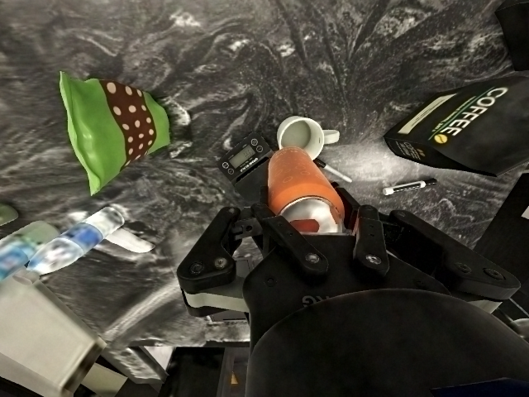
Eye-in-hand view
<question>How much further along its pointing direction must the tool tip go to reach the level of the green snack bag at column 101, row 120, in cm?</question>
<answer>10.3 centimetres</answer>
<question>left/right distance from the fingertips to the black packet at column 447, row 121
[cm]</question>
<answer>right by 25.6 centimetres</answer>
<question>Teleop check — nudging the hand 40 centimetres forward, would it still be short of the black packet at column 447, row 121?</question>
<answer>no</answer>
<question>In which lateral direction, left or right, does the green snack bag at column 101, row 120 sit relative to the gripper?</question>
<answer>left</answer>
